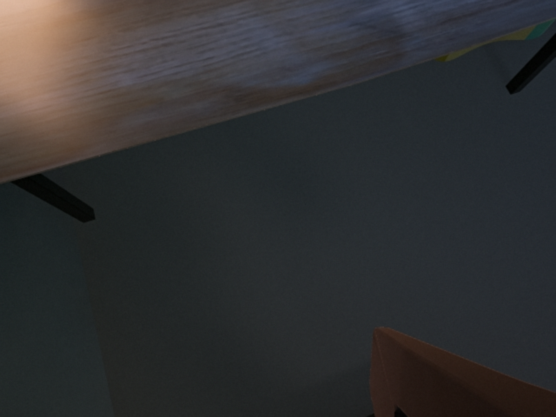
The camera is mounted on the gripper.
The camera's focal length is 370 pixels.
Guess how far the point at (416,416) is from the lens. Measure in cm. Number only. 4.9
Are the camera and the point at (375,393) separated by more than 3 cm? yes
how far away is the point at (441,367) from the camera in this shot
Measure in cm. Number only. 4.3
